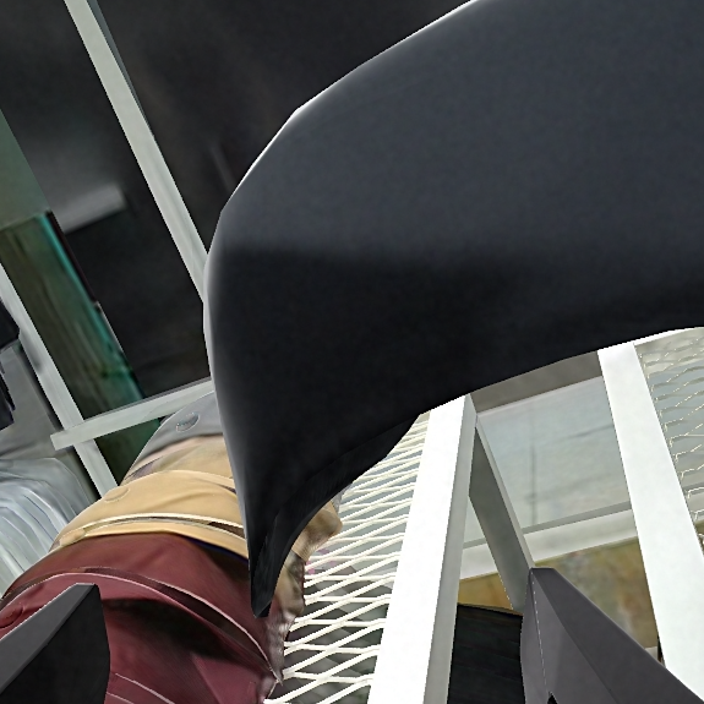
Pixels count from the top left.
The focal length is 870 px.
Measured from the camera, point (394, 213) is 0.094 meters away.
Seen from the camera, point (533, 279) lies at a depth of 0.090 meters.
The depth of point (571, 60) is 0.094 meters.
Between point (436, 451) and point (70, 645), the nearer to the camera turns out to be point (70, 645).
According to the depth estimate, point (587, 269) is 0.089 meters from the camera.
